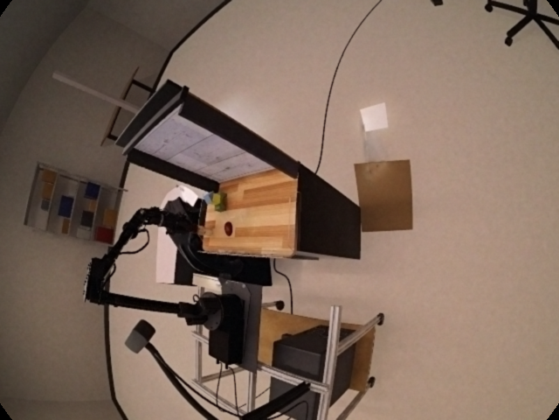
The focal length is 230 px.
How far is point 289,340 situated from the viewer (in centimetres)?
62.7

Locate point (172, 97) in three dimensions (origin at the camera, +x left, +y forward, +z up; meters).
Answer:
(0.194, 0.361, 0.204)

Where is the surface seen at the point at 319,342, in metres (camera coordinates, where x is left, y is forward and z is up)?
(-0.119, 0.616, -0.395)

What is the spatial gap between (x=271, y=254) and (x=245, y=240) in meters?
0.107

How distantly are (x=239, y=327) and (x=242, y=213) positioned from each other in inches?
13.34

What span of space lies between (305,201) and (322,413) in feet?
1.856

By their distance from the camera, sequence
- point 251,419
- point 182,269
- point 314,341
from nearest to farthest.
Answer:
point 251,419 → point 314,341 → point 182,269

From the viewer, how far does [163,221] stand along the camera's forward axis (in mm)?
642

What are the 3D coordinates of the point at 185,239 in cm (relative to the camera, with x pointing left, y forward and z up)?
(39.6, 92.9, -12.3)

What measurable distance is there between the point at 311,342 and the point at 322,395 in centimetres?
19.5

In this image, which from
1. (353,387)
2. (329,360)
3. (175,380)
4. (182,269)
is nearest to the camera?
(175,380)

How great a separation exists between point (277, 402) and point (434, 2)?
6.993 feet

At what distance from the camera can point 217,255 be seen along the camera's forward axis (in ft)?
3.181

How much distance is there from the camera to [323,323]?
83.8 centimetres

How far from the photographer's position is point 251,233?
2.205 ft

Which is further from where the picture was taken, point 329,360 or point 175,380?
point 329,360

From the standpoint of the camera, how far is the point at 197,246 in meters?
0.904

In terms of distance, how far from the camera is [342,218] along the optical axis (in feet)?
2.769

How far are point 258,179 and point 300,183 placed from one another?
148mm

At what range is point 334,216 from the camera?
0.781m

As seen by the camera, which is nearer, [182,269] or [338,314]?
[338,314]

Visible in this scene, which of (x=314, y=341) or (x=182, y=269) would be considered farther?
(x=182, y=269)

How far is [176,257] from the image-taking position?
1007 mm
